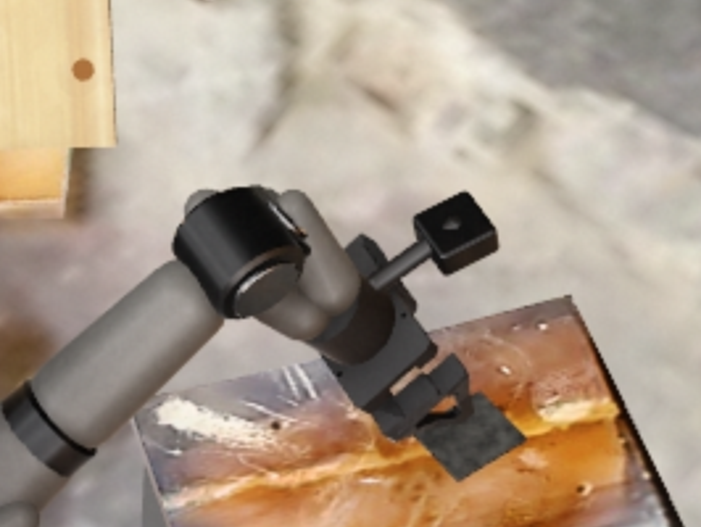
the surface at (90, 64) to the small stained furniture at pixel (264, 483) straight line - 1.8 feet
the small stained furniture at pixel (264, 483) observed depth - 6.6 feet
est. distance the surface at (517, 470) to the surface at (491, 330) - 0.4 feet
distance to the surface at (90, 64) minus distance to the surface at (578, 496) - 1.4 feet
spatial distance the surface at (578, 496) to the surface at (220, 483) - 0.8 feet
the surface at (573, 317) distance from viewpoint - 6.9 feet
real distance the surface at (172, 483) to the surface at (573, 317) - 1.1 feet
